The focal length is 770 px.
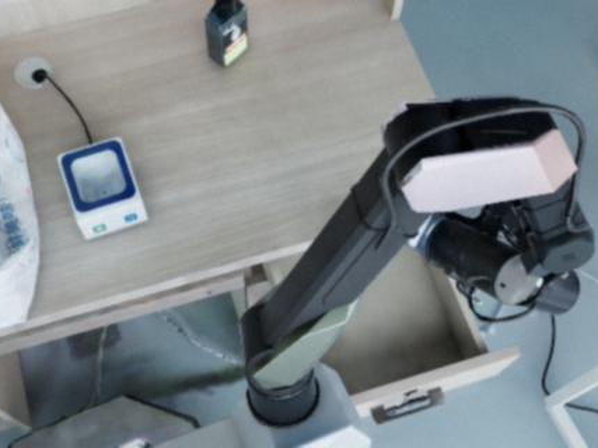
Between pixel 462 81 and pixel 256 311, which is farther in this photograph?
pixel 462 81

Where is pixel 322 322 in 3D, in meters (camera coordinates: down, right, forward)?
(0.098, 0.024, 0.770)

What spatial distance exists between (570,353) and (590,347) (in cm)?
5.0

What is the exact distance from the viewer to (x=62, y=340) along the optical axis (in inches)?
70.40

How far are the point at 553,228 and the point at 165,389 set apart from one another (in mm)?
1225

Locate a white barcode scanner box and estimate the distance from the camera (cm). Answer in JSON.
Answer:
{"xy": [97, 192], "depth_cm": 106.4}

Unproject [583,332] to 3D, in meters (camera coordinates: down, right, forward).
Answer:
(0.257, 0.674, 1.849)

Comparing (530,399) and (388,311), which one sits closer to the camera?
(388,311)

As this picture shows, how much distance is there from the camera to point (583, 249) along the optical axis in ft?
2.420

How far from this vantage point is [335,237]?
28.13 inches

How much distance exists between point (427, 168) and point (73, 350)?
4.484ft

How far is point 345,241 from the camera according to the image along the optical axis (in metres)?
0.698

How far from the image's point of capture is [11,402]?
160.0 centimetres

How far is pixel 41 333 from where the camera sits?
115.1 centimetres

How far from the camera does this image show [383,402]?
1.094 meters

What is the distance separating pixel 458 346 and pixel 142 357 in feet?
2.795

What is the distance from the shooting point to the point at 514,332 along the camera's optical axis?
1842 millimetres

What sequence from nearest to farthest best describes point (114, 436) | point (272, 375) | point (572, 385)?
point (272, 375) → point (114, 436) → point (572, 385)
